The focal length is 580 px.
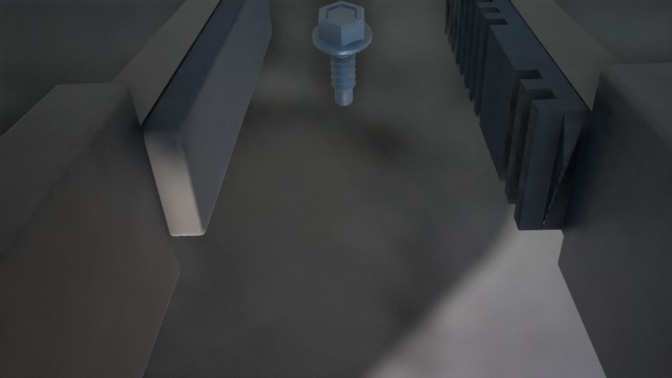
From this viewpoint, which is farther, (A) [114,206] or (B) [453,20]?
(B) [453,20]

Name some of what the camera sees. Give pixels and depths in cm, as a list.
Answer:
- blue screw (346, 19): 9.8 cm

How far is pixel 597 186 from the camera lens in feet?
0.143

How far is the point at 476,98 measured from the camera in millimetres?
70

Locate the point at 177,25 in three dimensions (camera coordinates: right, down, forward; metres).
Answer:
(-0.018, -0.019, 0.066)

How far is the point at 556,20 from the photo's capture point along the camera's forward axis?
6.1 centimetres

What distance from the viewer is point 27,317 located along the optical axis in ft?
0.099

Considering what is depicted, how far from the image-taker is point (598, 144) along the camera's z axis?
0.043 m

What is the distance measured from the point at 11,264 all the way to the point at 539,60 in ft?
0.149

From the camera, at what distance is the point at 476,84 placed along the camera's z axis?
0.070 meters

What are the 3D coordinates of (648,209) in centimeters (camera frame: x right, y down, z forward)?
(1.9, 0.1, 3.6)

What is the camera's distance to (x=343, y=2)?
101 millimetres

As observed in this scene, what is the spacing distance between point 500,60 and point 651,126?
0.024 metres

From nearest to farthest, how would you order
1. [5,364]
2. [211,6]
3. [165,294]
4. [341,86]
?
[5,364] → [165,294] → [211,6] → [341,86]

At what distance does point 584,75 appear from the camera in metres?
0.050

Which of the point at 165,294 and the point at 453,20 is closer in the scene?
the point at 165,294

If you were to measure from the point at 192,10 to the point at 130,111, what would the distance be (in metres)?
0.031
